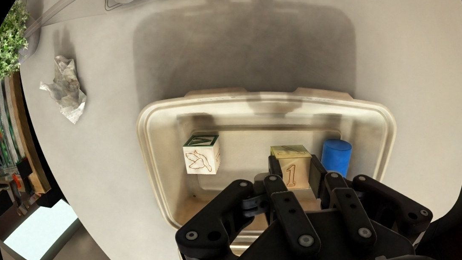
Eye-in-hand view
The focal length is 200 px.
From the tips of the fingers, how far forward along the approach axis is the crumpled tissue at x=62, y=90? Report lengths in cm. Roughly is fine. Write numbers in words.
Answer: Four centimetres
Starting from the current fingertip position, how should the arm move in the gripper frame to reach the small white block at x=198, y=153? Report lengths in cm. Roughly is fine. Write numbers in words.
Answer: Left by eight centimetres, up by one centimetre, forward by two centimetres
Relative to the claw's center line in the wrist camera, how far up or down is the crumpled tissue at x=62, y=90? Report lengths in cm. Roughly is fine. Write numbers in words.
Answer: Up by nine centimetres
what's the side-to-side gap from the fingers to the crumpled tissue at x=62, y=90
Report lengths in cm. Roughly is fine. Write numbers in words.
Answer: Left by twenty-nine centimetres
